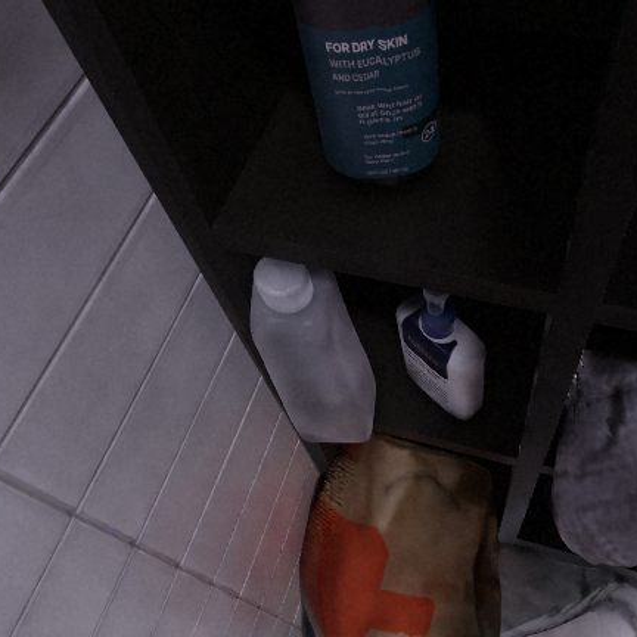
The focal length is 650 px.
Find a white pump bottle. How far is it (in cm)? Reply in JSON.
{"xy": [454, 392], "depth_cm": 49.5}
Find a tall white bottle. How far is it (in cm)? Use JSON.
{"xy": [338, 394], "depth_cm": 45.1}
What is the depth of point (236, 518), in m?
0.544
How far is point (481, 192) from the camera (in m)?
0.349
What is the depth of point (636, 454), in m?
0.456
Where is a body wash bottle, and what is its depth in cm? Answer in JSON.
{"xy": [366, 50], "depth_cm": 27.8}
